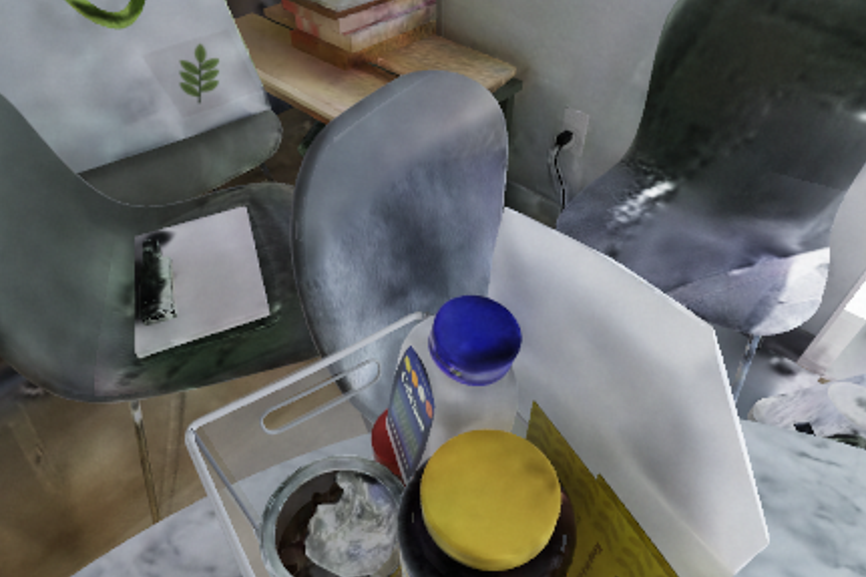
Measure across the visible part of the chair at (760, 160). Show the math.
True size ≈ 40.6 cm
Edges: (647, 99), (841, 204)
Size in pixels = √((841 − 647)² + (204 − 99)²) = 221 px
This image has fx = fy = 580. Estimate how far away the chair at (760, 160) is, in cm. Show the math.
Distance from the camera = focal length × true size ÷ size in pixels = 580 × 40.6 ÷ 221 = 106.6 cm
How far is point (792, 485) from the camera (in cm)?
40.5
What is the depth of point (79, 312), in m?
0.883
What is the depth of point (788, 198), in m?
1.066
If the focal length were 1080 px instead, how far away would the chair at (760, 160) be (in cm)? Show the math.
Distance from the camera = focal length × true size ÷ size in pixels = 1080 × 40.6 ÷ 221 = 198.4 cm
